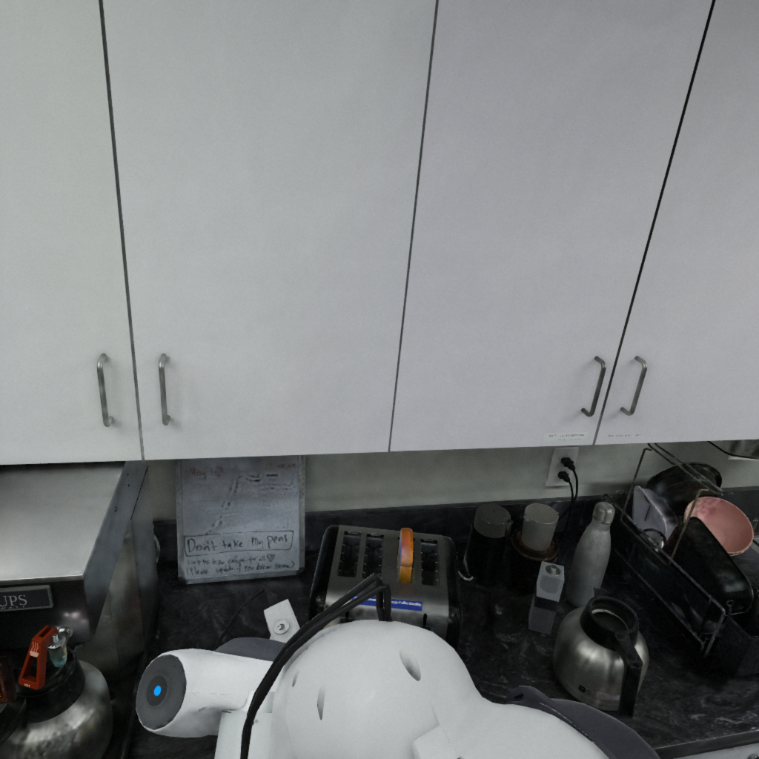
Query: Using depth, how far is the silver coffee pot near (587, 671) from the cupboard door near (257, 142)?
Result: 1049 mm
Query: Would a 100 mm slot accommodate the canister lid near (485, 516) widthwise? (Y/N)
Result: Y
